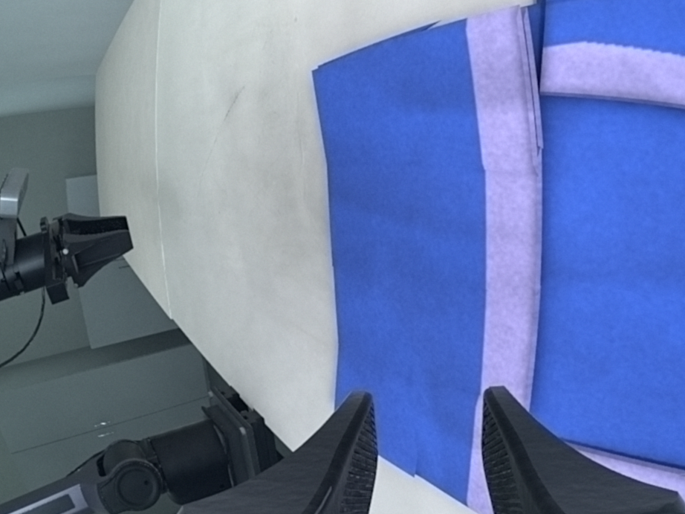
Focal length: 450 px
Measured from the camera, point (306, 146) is 13.0 inches away.
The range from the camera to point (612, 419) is 6.1 inches.
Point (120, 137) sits 43.5 inches from the camera.
